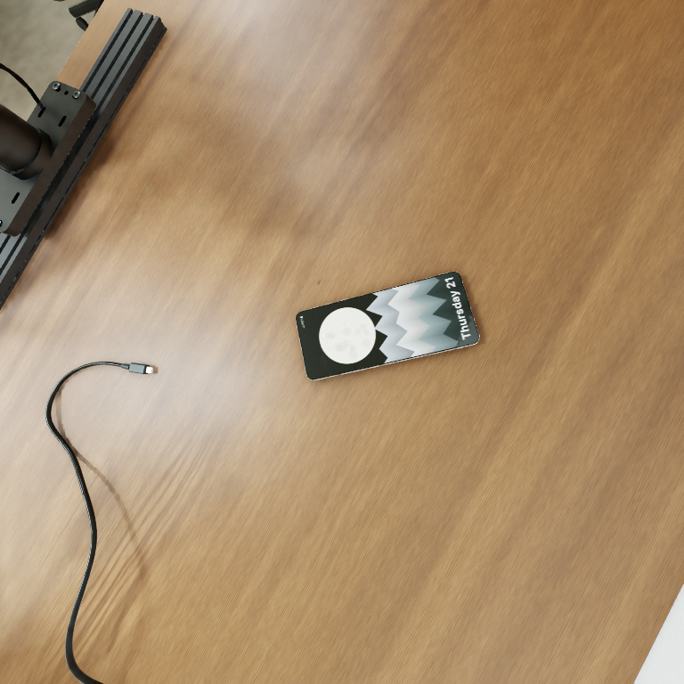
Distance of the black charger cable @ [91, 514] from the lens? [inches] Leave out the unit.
9

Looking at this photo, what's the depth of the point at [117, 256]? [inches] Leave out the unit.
11

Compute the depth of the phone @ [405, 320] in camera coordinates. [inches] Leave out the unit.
9

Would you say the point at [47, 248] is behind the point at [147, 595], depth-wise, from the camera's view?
yes

